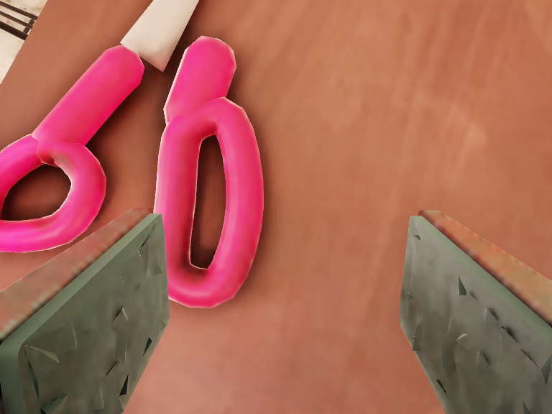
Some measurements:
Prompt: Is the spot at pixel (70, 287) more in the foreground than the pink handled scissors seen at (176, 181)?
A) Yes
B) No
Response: A)

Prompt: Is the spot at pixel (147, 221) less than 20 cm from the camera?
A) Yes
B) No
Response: A)

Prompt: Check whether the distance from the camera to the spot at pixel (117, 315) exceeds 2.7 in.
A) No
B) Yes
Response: A)

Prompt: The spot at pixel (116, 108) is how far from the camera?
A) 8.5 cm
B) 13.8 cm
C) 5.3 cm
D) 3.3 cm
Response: B)

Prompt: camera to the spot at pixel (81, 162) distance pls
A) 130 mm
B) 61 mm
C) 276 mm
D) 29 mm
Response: A)

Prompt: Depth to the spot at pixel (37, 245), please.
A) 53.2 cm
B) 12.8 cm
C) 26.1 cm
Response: B)

